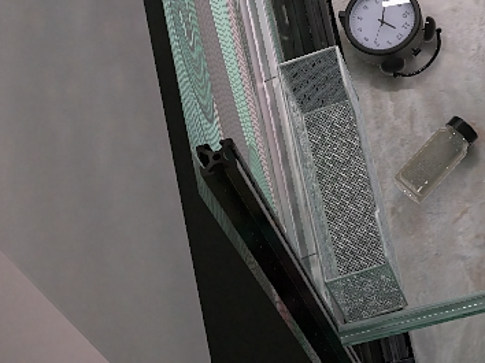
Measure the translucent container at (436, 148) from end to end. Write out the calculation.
True span ≈ 10.3 cm
Edge pixels: (404, 192), (460, 132)
Span in the image = sqrt((460 - 404)^2 + (192 - 132)^2) = 82 px
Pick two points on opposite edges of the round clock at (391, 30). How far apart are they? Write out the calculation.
True span ≈ 10.2 cm
Edge pixels: (363, 59), (418, 4)
Span in the image = sqrt((418 - 363)^2 + (59 - 4)^2) = 78 px
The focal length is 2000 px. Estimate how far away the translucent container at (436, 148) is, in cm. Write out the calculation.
Distance = focal length * true span / span in the image = 2000 * 10.3 / 82 = 251.2 cm
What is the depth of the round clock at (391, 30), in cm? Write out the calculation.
Distance = focal length * true span / span in the image = 2000 * 10.2 / 78 = 261.5 cm
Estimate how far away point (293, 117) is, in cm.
221.8
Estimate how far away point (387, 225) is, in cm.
221.6
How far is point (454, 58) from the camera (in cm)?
261.2
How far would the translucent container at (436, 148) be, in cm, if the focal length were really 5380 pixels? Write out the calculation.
Distance = focal length * true span / span in the image = 5380 * 10.3 / 82 = 675.8 cm
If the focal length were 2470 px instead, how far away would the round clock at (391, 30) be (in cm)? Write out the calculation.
Distance = focal length * true span / span in the image = 2470 * 10.2 / 78 = 323.0 cm
